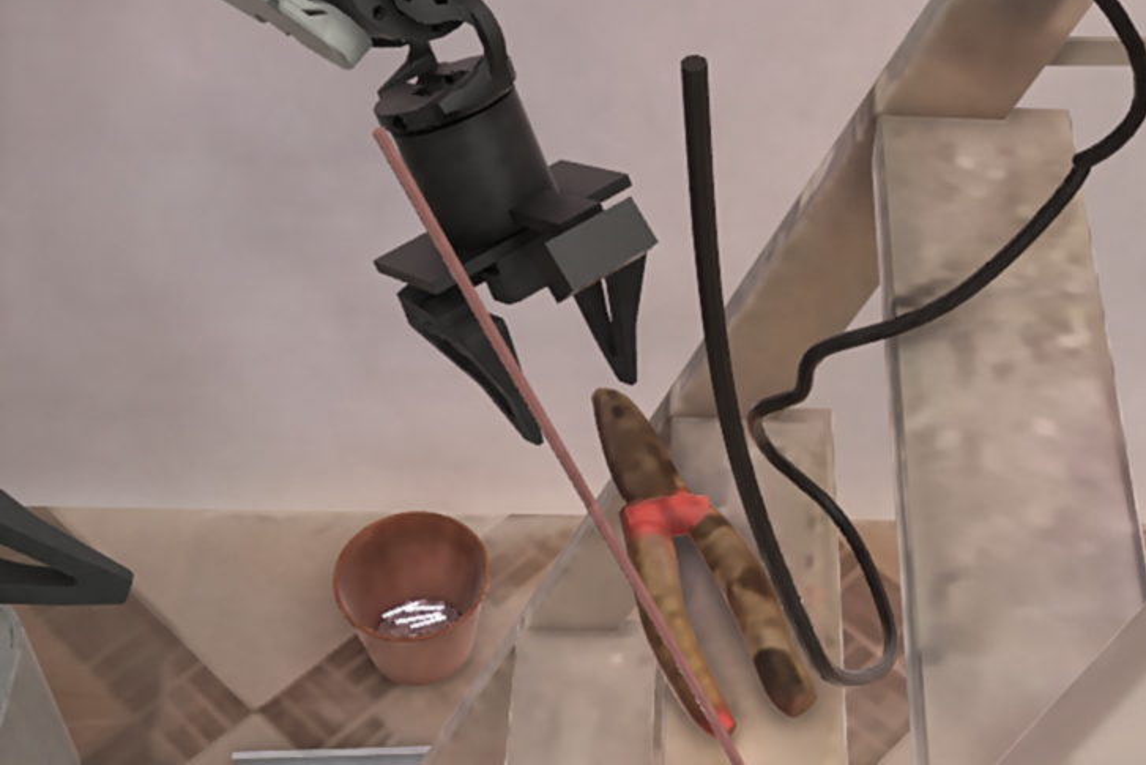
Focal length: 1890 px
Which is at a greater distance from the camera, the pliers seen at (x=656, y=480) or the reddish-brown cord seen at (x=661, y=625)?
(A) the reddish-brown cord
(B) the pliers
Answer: B
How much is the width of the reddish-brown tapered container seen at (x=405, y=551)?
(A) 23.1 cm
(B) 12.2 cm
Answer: B
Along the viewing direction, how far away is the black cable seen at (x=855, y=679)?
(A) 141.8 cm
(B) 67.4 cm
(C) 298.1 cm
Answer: B
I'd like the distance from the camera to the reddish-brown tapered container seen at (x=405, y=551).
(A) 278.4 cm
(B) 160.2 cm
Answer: B
